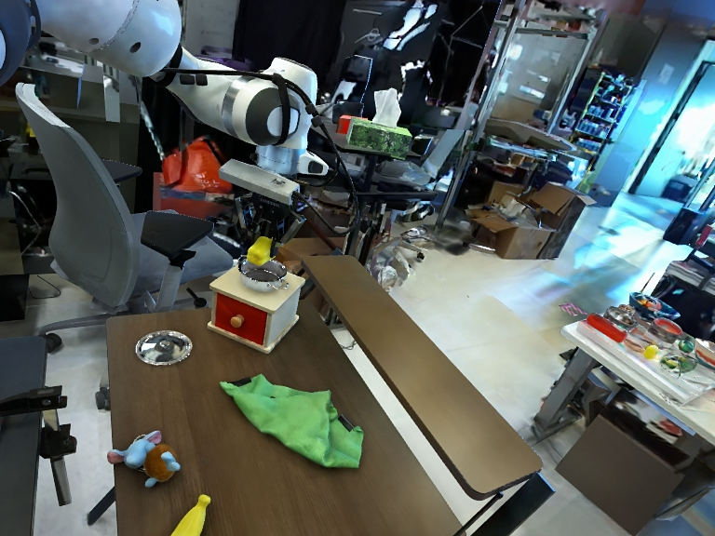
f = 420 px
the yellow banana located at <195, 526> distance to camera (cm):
52.3
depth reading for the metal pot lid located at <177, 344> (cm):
82.1
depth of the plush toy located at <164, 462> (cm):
57.3
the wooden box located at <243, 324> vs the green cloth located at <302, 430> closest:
green cloth
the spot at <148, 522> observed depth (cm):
54.0
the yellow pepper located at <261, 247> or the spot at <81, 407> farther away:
spot at <81, 407>
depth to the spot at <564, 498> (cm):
159.6
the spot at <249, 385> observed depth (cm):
77.7
